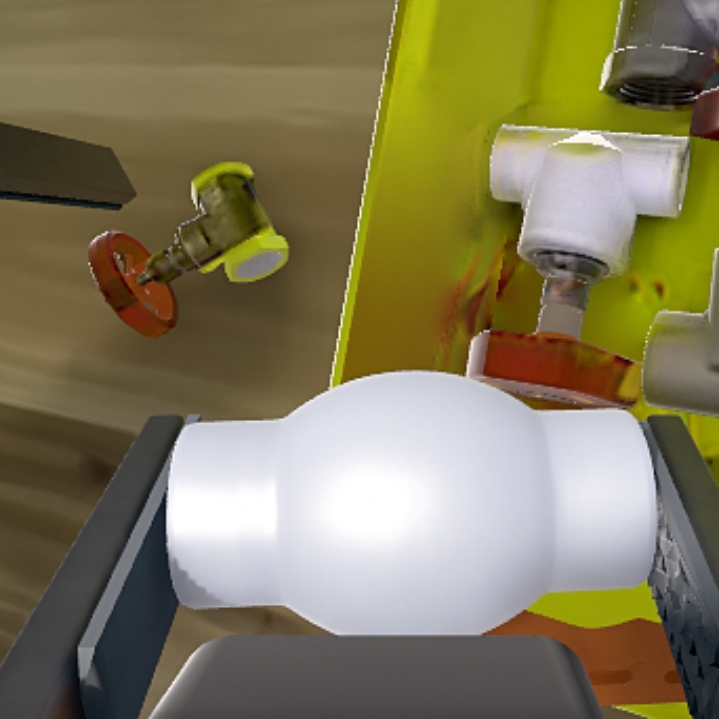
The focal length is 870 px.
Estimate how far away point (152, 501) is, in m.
0.13
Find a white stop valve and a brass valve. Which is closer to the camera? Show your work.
White stop valve: pixel (579, 226), depth ≈ 28.2 cm
Brass valve: pixel (234, 232), depth ≈ 35.6 cm
Depths: 28.2 < 35.6
Closer to the camera: white stop valve
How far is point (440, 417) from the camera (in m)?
0.12
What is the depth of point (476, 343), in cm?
29.0
